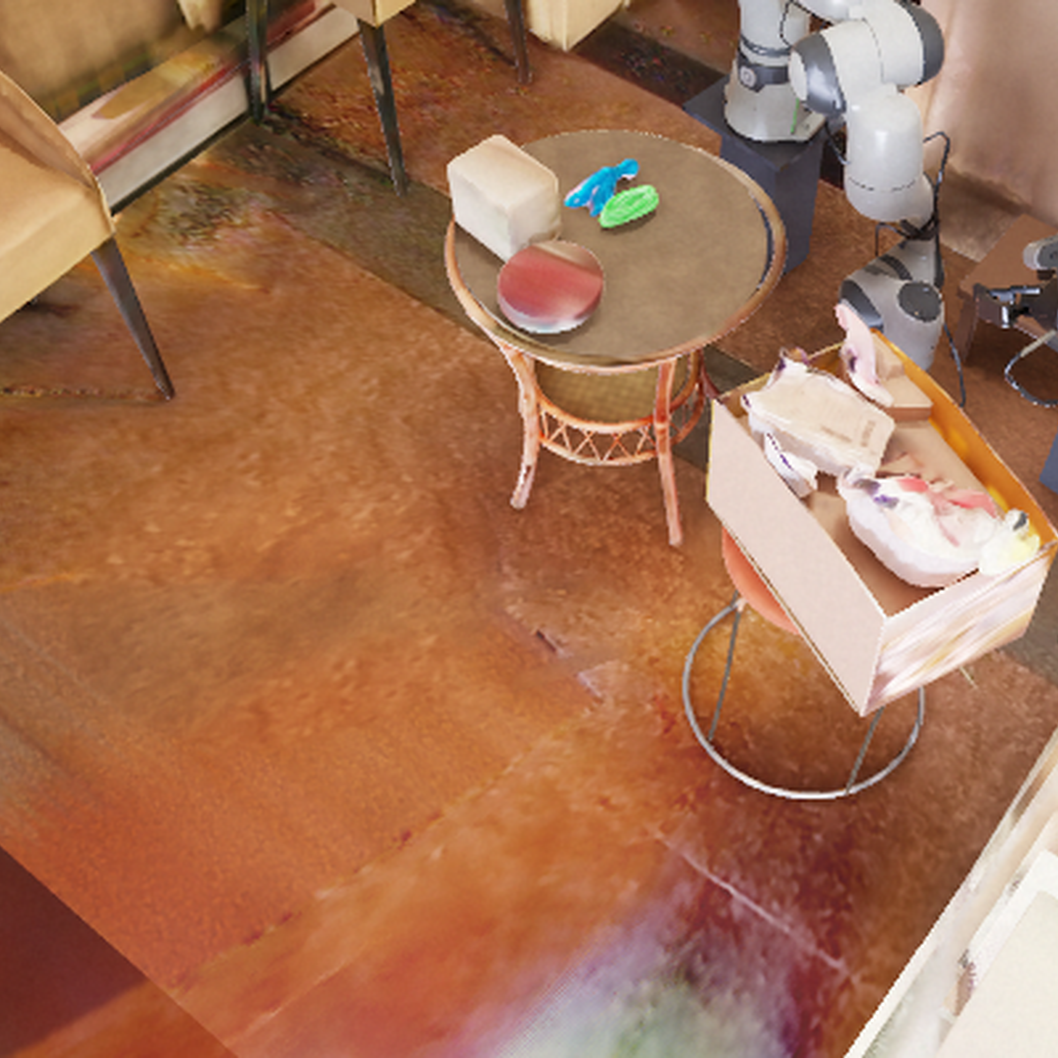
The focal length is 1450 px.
Question: how wide the red tin is? Tell me briefly.
Answer: Approximately 14 cm.

Question: What distance separates the off-white block from the camera? Tell me briefly.
Answer: Close to 199 cm.

Question: What's the depth of the red stool located at (757, 588) in this frame? Tell me briefly.
Answer: 188 cm, roughly.

Question: Roughly how far is the rattan table located at (675, 284) from the red stool located at (757, 588) in the actual scene? Answer in a sentence.
Answer: I'd say 47 cm.

